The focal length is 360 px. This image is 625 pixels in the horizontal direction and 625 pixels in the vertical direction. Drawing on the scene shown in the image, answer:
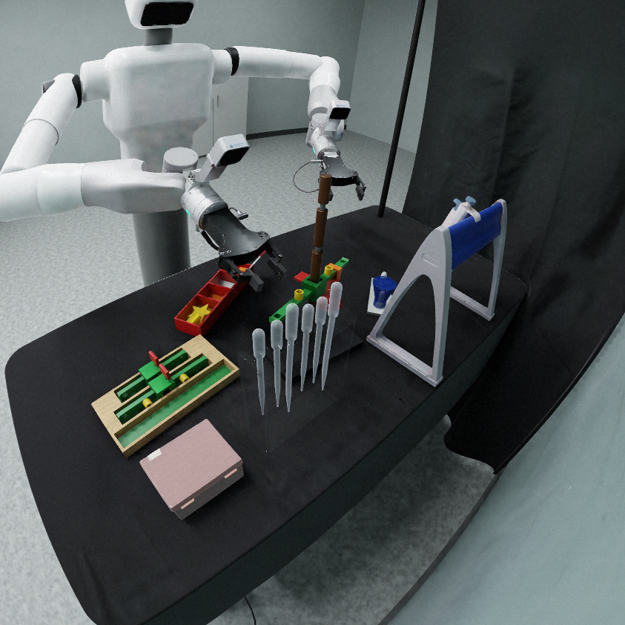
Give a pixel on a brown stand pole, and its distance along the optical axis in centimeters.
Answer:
[316, 265], 55.0 centimeters

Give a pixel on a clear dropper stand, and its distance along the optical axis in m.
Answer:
[283, 425], 0.524 m

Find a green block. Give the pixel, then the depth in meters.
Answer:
(313, 292), 0.568 meters

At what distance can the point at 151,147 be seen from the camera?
766 millimetres

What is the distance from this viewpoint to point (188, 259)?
1.091 m

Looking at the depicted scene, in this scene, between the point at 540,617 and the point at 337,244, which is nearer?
the point at 540,617

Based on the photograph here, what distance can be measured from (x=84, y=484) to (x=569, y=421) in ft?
3.255

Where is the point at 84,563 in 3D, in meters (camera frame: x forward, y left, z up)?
(0.330, 0.313, -0.326)

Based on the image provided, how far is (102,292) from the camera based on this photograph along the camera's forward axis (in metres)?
1.888

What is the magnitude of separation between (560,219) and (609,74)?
1.335 ft

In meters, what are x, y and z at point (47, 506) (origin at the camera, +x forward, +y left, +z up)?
(0.378, 0.397, -0.276)

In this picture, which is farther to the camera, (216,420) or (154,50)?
(154,50)

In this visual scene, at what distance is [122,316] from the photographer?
0.694m

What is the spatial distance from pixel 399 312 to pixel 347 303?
0.383ft

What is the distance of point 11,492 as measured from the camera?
3.111 feet

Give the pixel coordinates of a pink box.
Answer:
(207, 457)

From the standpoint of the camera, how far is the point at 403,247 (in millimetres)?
997

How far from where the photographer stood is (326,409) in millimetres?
567

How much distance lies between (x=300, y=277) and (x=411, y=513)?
98.4 centimetres

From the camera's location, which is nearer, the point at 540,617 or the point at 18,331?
the point at 540,617

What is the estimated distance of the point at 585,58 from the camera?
0.513m
